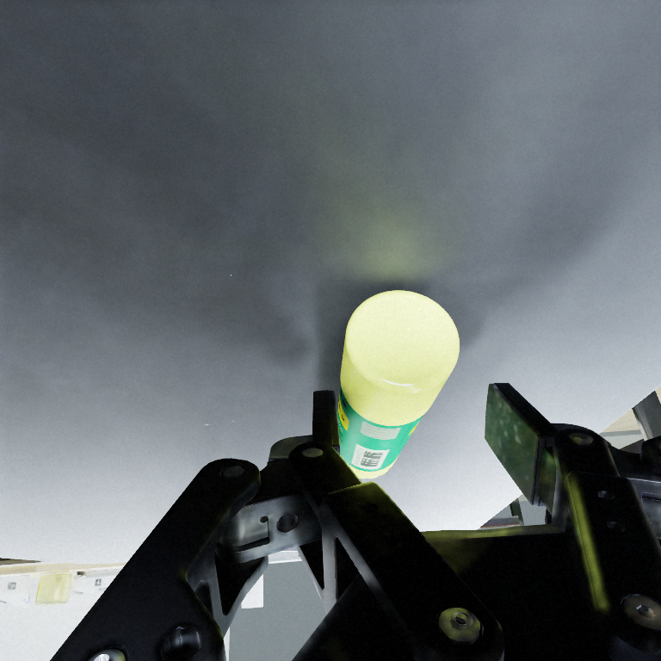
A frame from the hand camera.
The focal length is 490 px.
Q: How far must the arm move sideways so the gripper is aligned with the spot at (x=509, y=374), in meters? A rough figure will do. Just the number. Count right as positive.
A: 0.05
Q: How far is the fingertip position from the spot at (x=577, y=325), in meters? A rough figure will do. Just the number.
A: 0.06
Q: how much further does the gripper need to advance to be level with the spot at (x=509, y=374)
I need it in meters. A rough figure will do. Just the number.
A: 0.03
Q: Along the approach axis only, how far from the fingertips to the spot at (x=589, y=360), in meters? A rough figure will do. Just the number.
A: 0.03
Q: left/right + up/down from the gripper's centerline to the spot at (x=589, y=360)
I need it in meters. A rough figure will do. Just the number. Use signs: + is right and up.
A: 0.08, 0.01
